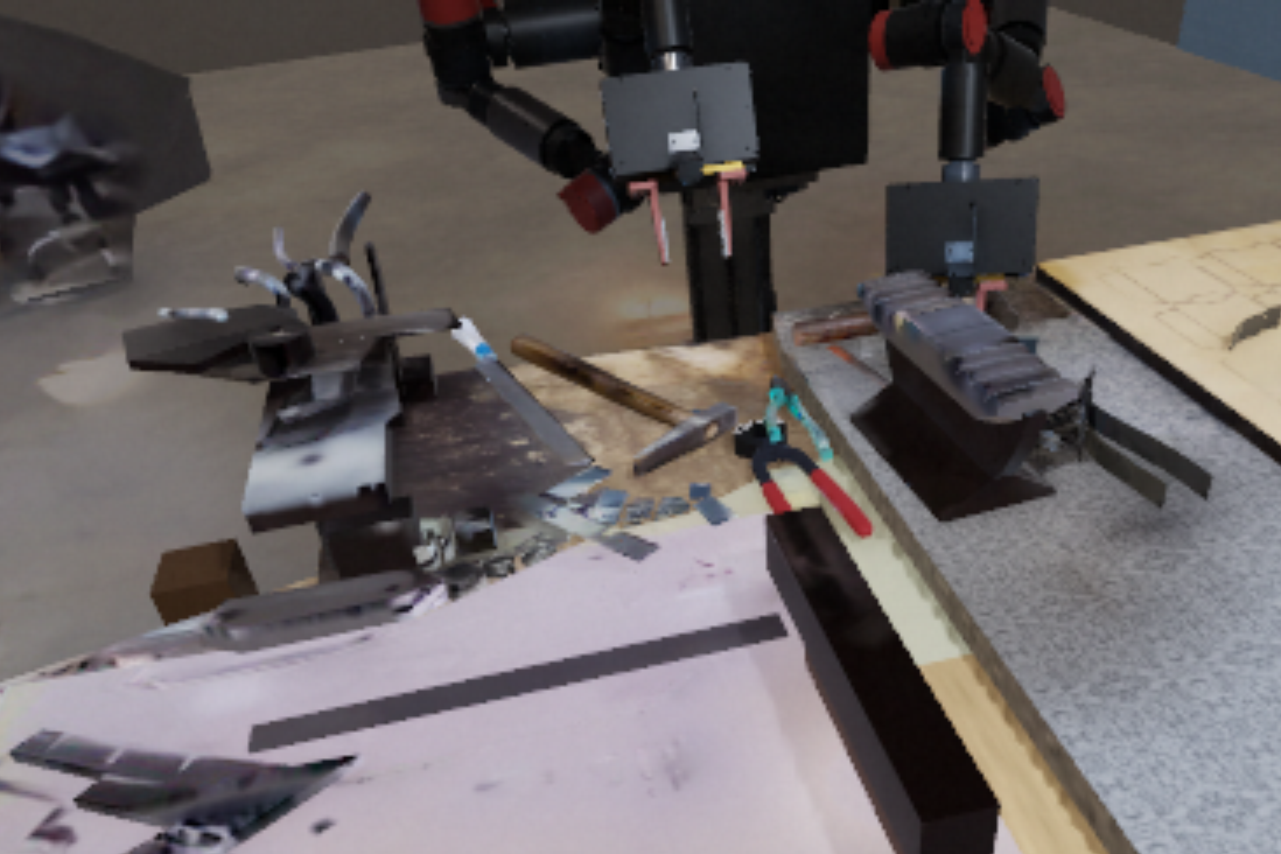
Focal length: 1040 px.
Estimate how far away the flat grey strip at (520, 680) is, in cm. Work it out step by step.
Physical size ≈ 40.8 cm
Opposite edges: (248, 740), (783, 624)
Size in the image = √((783 - 248)² + (740 - 624)²) = 547 px
Depth = focal length × physical size / size in the image = 1040 × 40.8 / 547 = 77.6 cm
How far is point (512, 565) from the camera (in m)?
0.913
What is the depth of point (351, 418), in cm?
95.4
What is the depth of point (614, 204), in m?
1.174
